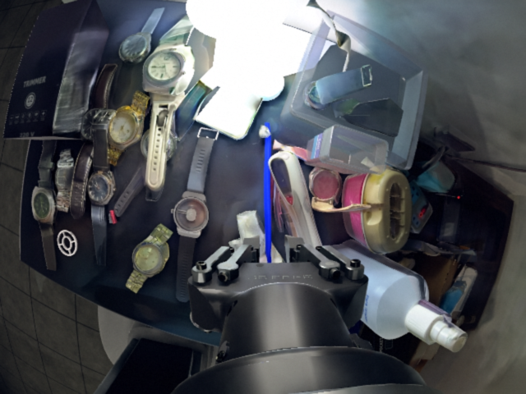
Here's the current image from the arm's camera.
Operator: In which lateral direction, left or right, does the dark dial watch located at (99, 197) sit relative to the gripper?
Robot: With respect to the fingers, the dark dial watch located at (99, 197) is located on the left.
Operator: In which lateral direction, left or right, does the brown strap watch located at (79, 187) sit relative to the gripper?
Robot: With respect to the fingers, the brown strap watch located at (79, 187) is located on the left.
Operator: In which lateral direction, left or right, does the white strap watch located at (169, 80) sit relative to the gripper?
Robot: With respect to the fingers, the white strap watch located at (169, 80) is located on the left.
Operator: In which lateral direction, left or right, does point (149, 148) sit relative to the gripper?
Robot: With respect to the fingers, point (149, 148) is located on the left.
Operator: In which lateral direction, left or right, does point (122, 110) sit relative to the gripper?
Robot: With respect to the fingers, point (122, 110) is located on the left.
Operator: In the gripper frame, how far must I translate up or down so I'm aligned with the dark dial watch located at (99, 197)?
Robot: The up/down move of the end effector in its own frame that lines it up with the dark dial watch located at (99, 197) is 3.3 centimetres up.
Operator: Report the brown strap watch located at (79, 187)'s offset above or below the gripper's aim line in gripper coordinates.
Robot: The up/down offset of the brown strap watch located at (79, 187) from the tool axis, in gripper coordinates, is 4.8 centimetres up.
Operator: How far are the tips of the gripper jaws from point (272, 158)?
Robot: The straight-line distance between the gripper tips and point (272, 158) is 9.8 centimetres.
